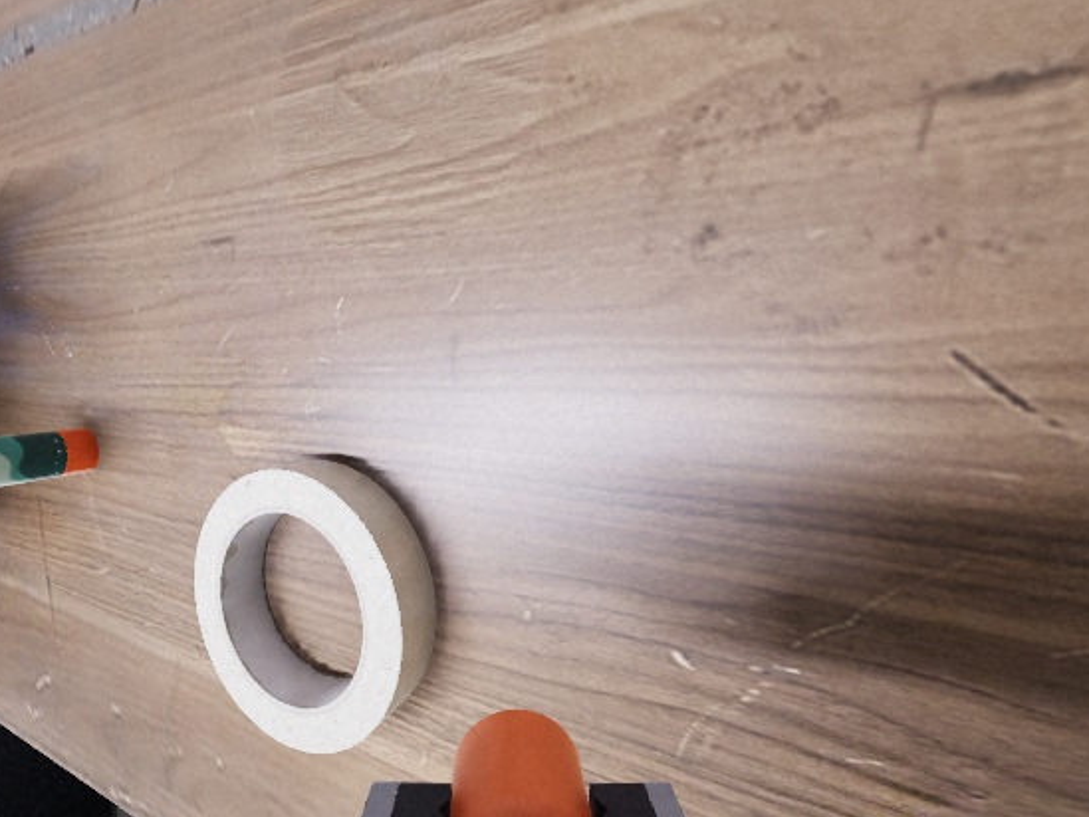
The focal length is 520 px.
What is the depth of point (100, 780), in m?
0.32
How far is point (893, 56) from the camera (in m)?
0.14
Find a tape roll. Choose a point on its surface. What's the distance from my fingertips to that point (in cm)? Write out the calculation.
Where the fingertips would meet: at (520, 809), depth ~ 9.9 cm
Tape roll: at (375, 532), depth ~ 19.3 cm
Ahead = object depth - fingertip depth = 19.3 - 9.9 = 9.4 cm
Right of the fingertips ~ -4.9 cm
Down from the fingertips ~ -2.7 cm
Distance = sqrt(ahead**2 + right**2 + down**2) = sqrt(9.4**2 + (-4.9)**2 + (-2.7)**2) = 10.9 cm
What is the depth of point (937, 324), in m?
0.14
